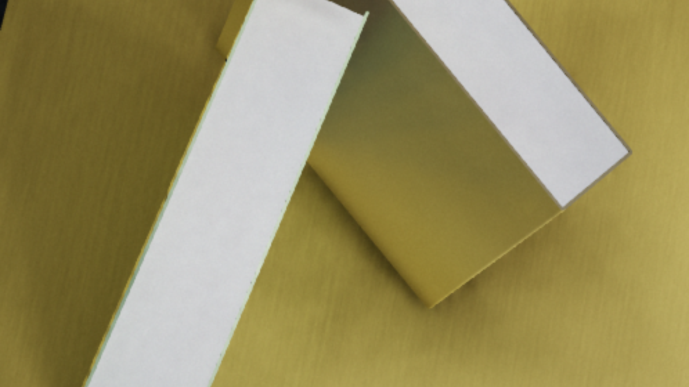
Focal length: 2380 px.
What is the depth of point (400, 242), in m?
1.099
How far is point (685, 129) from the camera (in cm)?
118.1
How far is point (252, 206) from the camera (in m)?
0.858
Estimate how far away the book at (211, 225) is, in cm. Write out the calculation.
Physical size ≈ 4.1 cm
Edges: (162, 204), (268, 250)
Apparent size = √((268 − 162)² + (250 − 204)²) = 116 px
Distance = focal length × physical size ÷ apparent size = 2380 × 4.1 ÷ 116 = 84.1 cm
